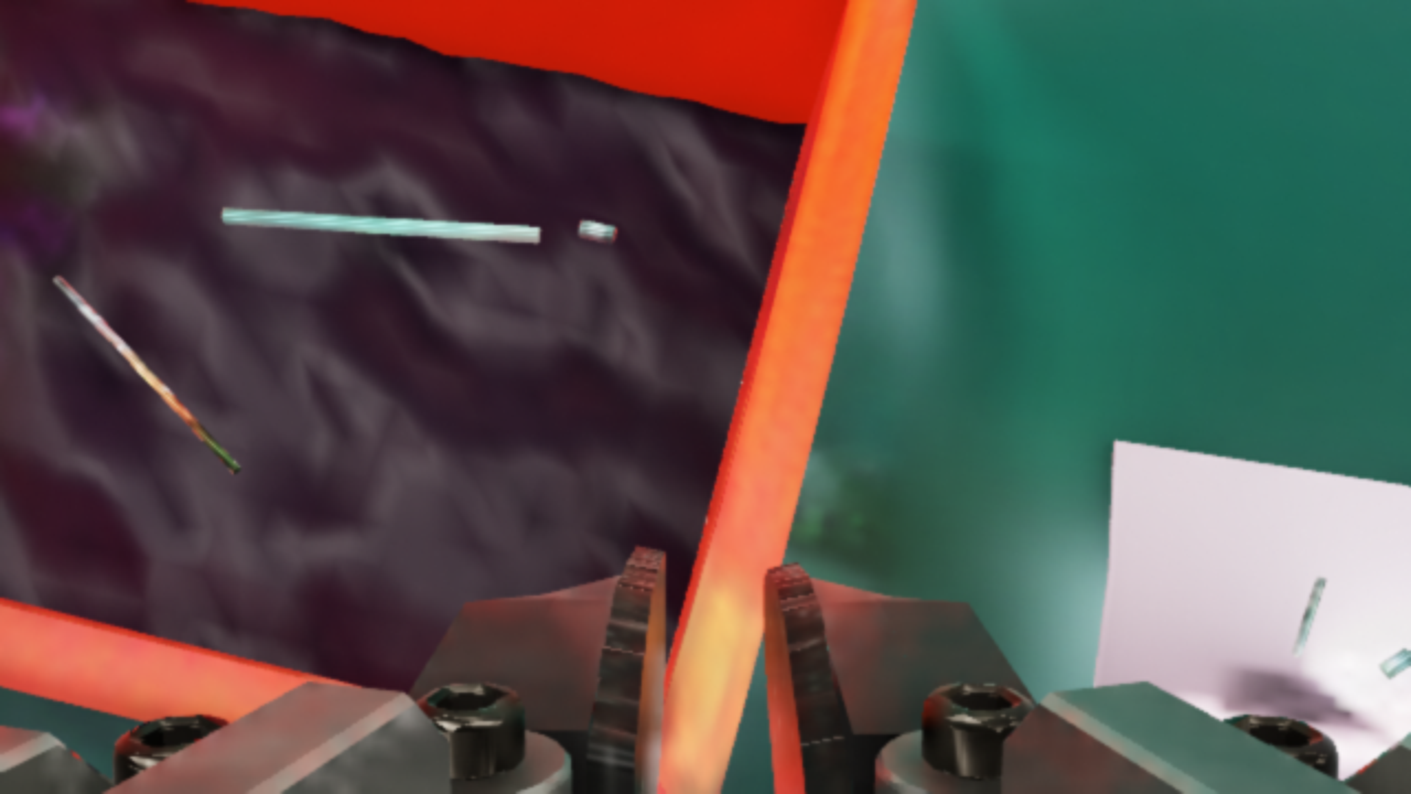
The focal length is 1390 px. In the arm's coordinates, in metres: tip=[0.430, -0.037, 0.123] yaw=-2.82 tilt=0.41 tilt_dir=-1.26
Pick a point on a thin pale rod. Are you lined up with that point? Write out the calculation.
Thin pale rod: at (428, 228)
Going straight down, the gripper lands at: (711, 645)
Gap right in the picture ≈ -0.046 m
Gap up in the picture ≈ 0.073 m
Picture right, in the arm's axes = (cos(yaw), sin(yaw)) = (cos(-2.82), sin(-2.82)) = (-0.949, -0.316)
Picture up, in the arm's axes = (-sin(yaw), cos(yaw)) = (0.316, -0.949)
Move = gap right * picture right + gap up * picture up = -0.046 * (-0.949, -0.316) + 0.073 * (0.316, -0.949) = (0.067, -0.055) m
Target = tip + move = (0.430, -0.037) + (0.067, -0.055) = (0.497, -0.092) m
Distance to move = sqrt(0.067^2 + (-0.055)^2) = 0.087 m
Lined up (within 0.02 m)? 0.087 >= 0.02, so no
